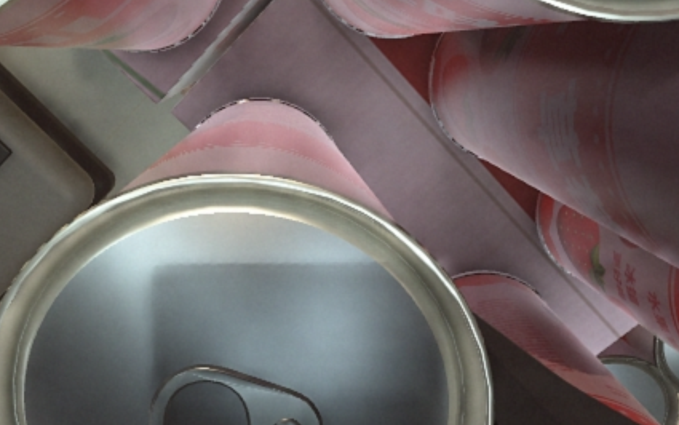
distance camera pixel (580,135)
Answer:
16.1 cm
How far off is pixel (258,227) from pixel (580,135)?
Answer:
9.7 cm
Estimate how far from the lens pixel (401,162) is.
Answer:
32.5 cm
Measure pixel (173,361) to pixel (401,162), straight line.
Answer:
24.2 cm
